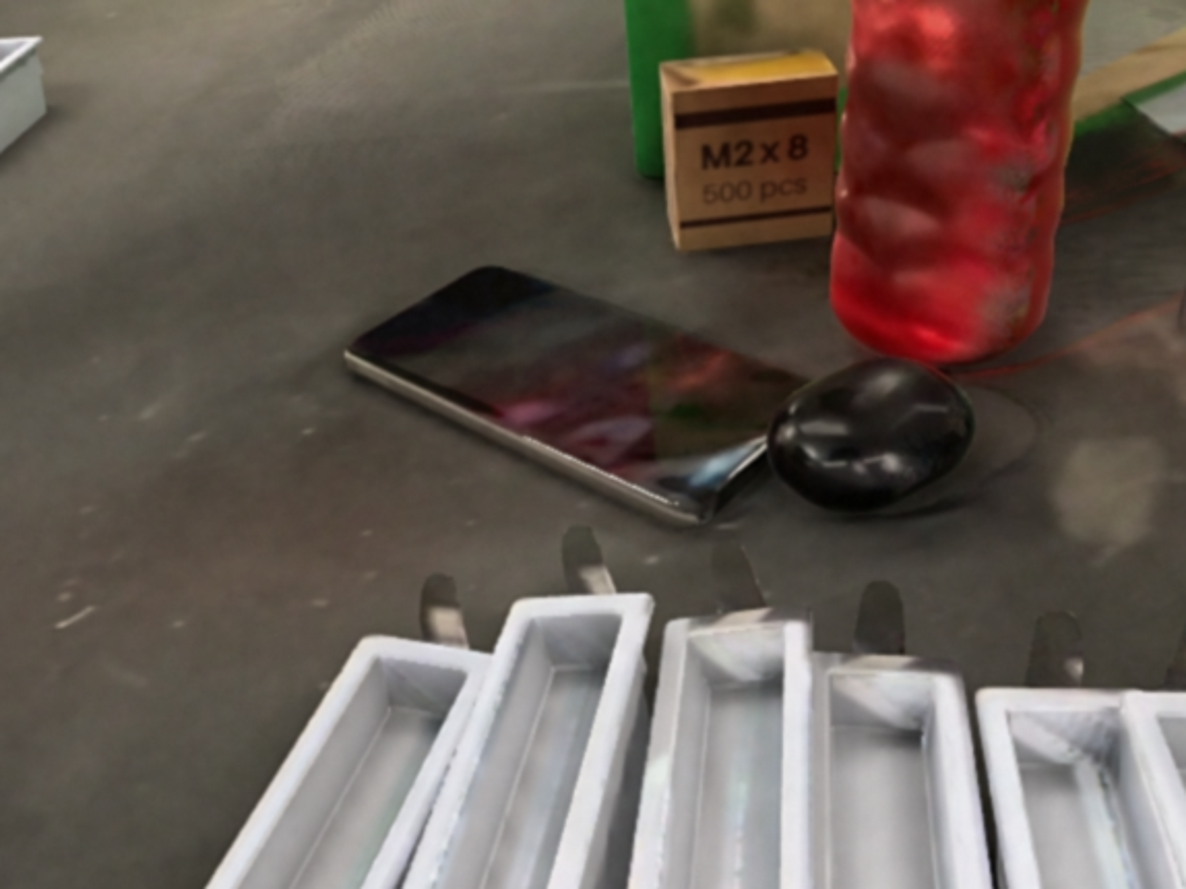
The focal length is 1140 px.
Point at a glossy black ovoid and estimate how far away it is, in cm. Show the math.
Position in the image: (889, 412)
Endpoints: (781, 479), (962, 389)
Size in the image = √((962 - 781)² + (479 - 389)²) = 202 px
True size ≈ 6.3 cm
Distance = focal length × true size / size in the image = 1140 × 6.3 / 202 = 35.6 cm
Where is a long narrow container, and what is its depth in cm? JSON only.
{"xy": [734, 763], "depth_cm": 24.7}
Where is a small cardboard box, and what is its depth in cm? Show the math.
Position in the image: (759, 149)
Endpoints: (743, 53), (763, 241)
Size in the image = √((763 - 743)² + (241 - 53)²) = 189 px
True size ≈ 7.6 cm
Distance = focal length × true size / size in the image = 1140 × 7.6 / 189 = 45.8 cm
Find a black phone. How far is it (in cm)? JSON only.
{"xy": [554, 400], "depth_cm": 38.9}
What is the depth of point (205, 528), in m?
0.36
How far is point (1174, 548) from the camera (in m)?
0.33
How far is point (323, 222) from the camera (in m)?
0.54
